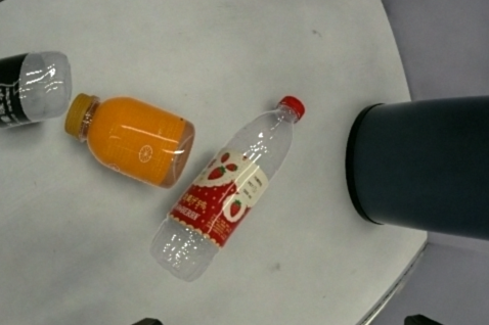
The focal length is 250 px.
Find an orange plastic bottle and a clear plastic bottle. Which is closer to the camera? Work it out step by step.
Orange plastic bottle: pixel (120, 120), depth ≈ 16.1 cm
Clear plastic bottle: pixel (197, 239), depth ≈ 20.5 cm
Comparison: 16.1 < 20.5
Closer: orange plastic bottle
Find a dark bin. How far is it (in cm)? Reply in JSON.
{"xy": [410, 147], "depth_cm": 30.5}
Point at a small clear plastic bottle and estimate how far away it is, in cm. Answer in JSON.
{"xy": [21, 78], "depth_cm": 10.5}
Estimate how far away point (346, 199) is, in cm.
40.6
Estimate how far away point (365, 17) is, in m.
0.423
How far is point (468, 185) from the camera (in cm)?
24.2
